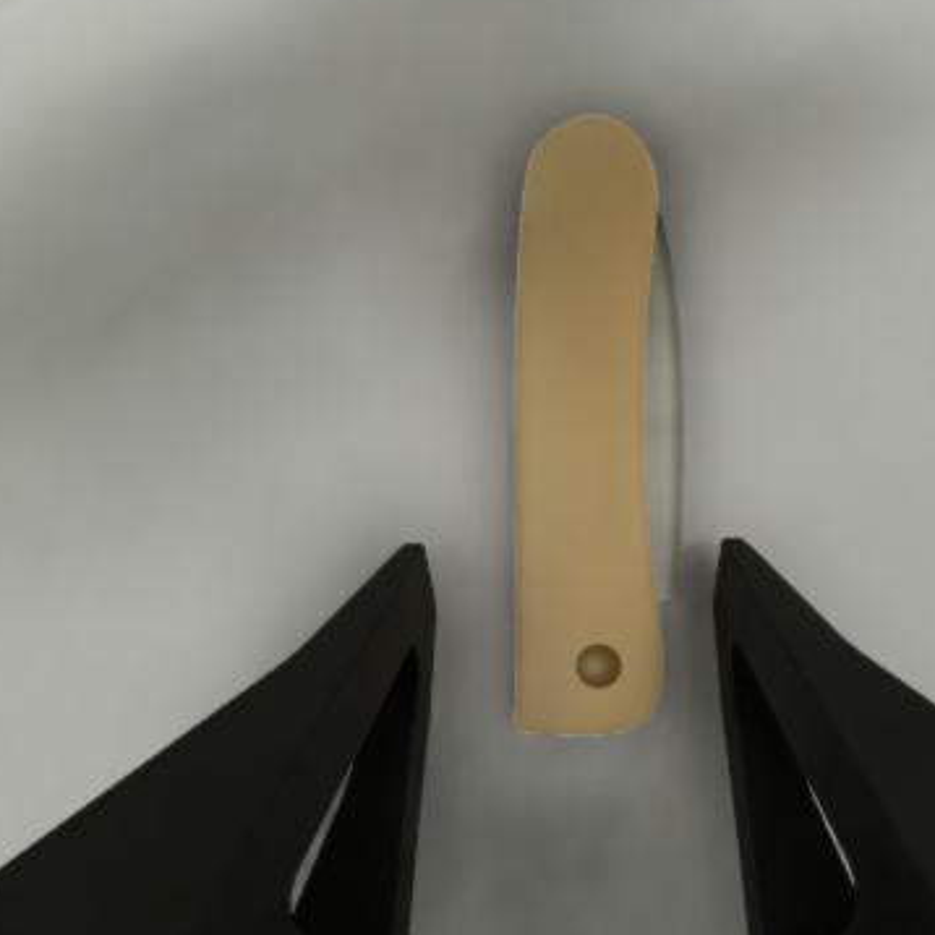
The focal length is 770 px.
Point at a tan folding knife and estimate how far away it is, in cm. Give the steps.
Pixel: (602, 387)
Endpoints: (514, 425), (683, 426)
Size in the image = sqrt((683 - 514)**2 + (426 - 425)**2) = 169 px
Actual size ~ 2.6 cm
Depth = focal length * actual size / size in the image = 770 * 2.6 / 169 = 11.8 cm
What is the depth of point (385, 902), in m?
0.084
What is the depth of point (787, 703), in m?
0.075
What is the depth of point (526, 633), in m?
0.112
